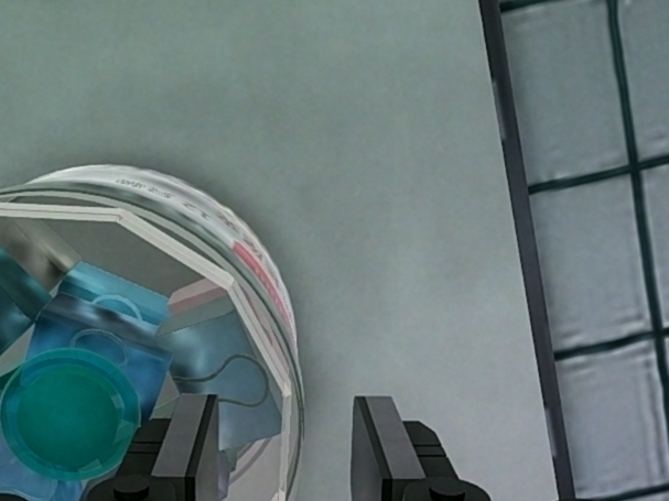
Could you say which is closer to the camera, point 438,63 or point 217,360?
point 217,360

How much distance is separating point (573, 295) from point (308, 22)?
0.102 meters

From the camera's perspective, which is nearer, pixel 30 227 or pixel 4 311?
pixel 4 311

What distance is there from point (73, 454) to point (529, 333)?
122 millimetres

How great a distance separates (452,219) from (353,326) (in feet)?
0.125

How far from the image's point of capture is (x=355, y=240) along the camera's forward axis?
0.708 ft

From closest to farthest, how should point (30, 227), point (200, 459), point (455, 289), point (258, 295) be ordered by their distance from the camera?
point (200, 459), point (258, 295), point (30, 227), point (455, 289)

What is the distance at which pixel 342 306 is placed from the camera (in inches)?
8.63

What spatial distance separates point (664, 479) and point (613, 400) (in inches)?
1.18

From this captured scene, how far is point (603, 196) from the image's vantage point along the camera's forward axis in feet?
0.736

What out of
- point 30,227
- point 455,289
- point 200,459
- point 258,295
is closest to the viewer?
point 200,459

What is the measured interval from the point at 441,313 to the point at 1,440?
0.373 ft

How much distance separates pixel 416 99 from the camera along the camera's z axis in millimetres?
210

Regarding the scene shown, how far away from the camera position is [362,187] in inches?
8.39

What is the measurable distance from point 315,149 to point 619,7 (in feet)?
0.277

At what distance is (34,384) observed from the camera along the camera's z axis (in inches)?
6.62

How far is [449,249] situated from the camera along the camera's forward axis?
21.8 cm

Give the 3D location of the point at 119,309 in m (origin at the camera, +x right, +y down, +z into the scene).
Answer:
(-0.051, 0.014, 0.193)

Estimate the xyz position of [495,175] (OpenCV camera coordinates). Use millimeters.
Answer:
(41, -19, 215)

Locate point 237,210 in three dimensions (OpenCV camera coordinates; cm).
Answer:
(-2.5, -1.0, 21.2)

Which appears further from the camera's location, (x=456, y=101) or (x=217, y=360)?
(x=456, y=101)

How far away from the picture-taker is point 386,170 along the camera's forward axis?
0.213m

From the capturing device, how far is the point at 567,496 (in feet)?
0.768
